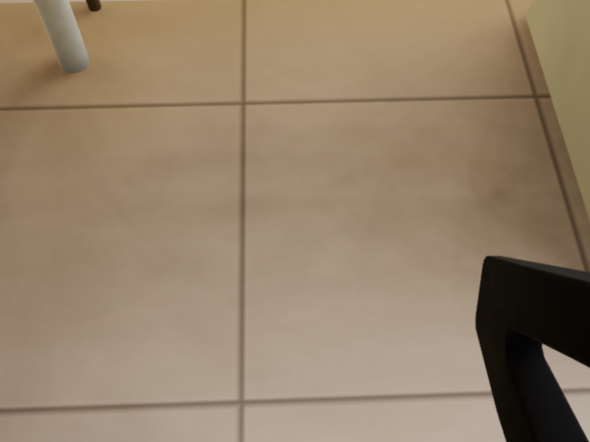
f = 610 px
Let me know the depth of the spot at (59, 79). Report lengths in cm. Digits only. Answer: 91.3
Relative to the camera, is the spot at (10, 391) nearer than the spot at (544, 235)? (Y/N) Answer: Y
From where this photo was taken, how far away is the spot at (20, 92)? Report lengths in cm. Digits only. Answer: 89.9
